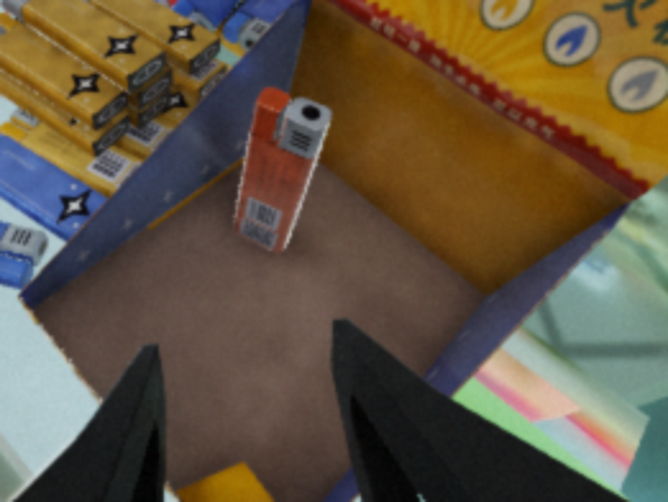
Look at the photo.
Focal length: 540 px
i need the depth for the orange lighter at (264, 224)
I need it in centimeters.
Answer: It's roughly 22.2 centimeters from the lens.
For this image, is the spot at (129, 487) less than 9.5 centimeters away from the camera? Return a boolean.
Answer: true
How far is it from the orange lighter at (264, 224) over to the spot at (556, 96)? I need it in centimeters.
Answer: Close to 11.2 centimeters.
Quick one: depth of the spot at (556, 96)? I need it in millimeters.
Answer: That's 177 millimeters.
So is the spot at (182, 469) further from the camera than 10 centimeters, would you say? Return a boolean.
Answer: true
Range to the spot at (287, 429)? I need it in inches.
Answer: Close to 8.1 inches.
